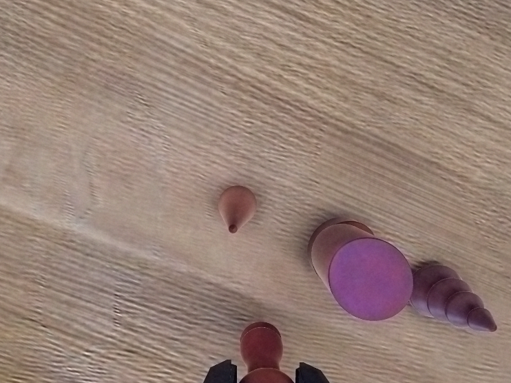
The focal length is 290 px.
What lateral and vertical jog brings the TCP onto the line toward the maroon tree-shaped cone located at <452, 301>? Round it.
Roughly 10cm right and 3cm up.
